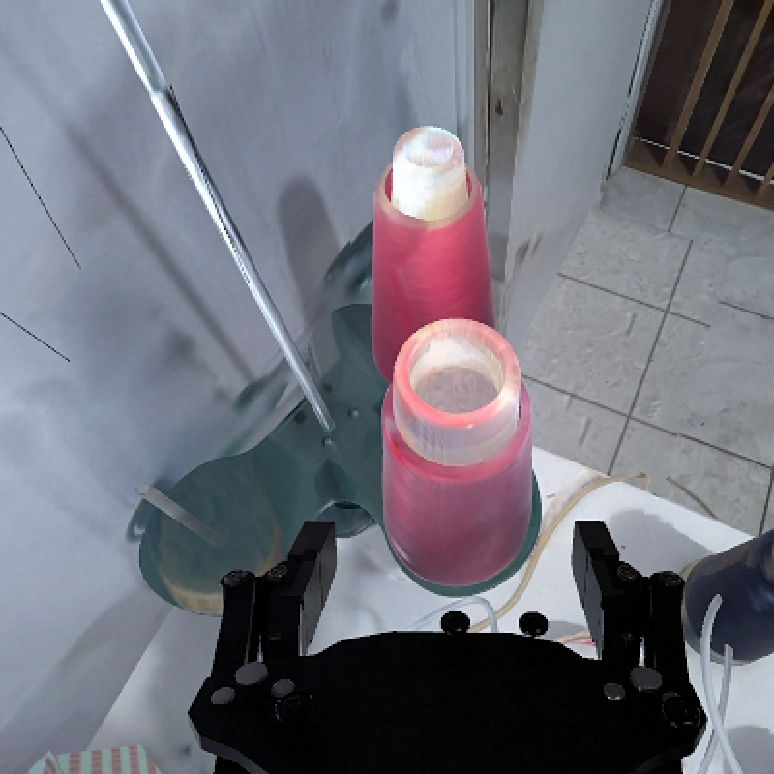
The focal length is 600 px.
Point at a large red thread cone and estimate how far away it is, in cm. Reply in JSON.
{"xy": [459, 387], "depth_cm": 24.4}
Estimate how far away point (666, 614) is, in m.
0.13
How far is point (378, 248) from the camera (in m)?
0.29
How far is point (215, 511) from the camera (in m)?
0.35
